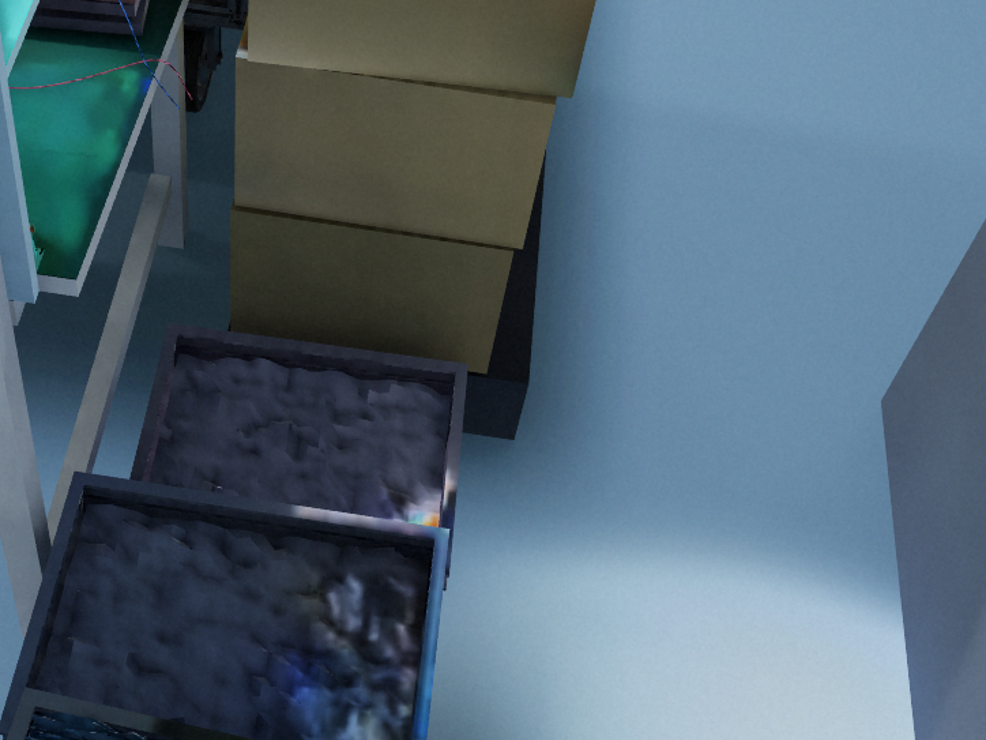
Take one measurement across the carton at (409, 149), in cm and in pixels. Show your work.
Actual span: about 36.1 cm
Opposite edges: (235, 109), (538, 179)
Apparent span = sqrt((538 - 235)^2 + (179 - 109)^2) = 311 px
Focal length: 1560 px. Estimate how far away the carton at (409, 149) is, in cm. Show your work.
Distance from the camera = focal length * actual span / apparent span = 1560 * 36.1 / 311 = 181.1 cm
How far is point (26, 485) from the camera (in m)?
1.647
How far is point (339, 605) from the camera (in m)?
1.704
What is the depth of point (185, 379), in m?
2.022
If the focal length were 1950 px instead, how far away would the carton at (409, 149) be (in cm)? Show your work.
Distance from the camera = focal length * actual span / apparent span = 1950 * 36.1 / 311 = 226.4 cm
